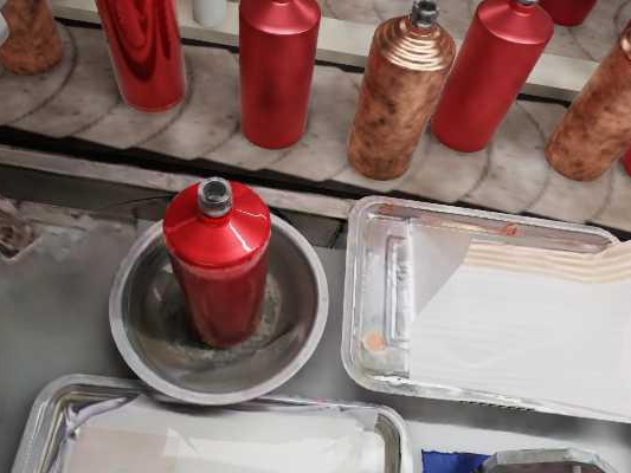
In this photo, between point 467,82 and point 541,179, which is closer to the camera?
point 467,82

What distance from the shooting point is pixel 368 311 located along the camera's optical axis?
1.702ft

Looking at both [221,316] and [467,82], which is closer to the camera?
[221,316]

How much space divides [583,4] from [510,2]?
344mm

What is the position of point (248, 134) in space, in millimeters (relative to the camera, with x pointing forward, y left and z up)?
(613, 79, 120)

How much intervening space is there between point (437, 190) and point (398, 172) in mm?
53

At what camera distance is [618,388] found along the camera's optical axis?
48.3 cm

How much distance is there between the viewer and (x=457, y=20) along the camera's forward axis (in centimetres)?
79.6

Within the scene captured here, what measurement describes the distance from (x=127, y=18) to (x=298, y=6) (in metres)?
0.17

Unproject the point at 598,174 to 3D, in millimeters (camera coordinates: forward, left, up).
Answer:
(636, -335, 74)

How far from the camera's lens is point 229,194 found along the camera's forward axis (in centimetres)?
36.8

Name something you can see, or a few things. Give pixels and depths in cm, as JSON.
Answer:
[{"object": "tray", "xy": [380, 229], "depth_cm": 57.0}, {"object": "red bottle", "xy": [143, 47], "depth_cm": 55.1}, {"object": "copper bottle", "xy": [624, 84], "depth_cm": 53.5}]

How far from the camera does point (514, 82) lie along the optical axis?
55.9 centimetres

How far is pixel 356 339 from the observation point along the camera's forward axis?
0.49 m

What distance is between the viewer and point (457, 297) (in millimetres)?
539

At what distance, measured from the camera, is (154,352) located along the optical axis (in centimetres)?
50.4

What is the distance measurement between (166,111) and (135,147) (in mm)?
65

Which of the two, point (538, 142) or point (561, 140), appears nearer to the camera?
point (561, 140)
